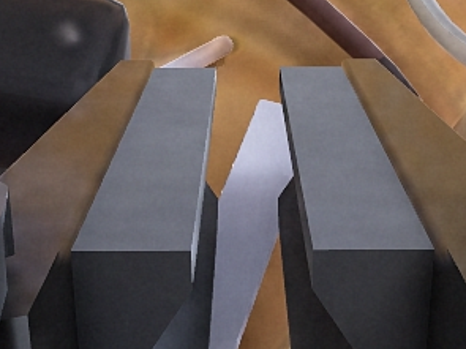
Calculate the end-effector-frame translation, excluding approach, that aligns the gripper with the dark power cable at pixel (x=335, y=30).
1.4 centimetres right and 0.7 centimetres up
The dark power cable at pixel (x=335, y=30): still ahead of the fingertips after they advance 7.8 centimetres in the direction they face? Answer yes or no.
no
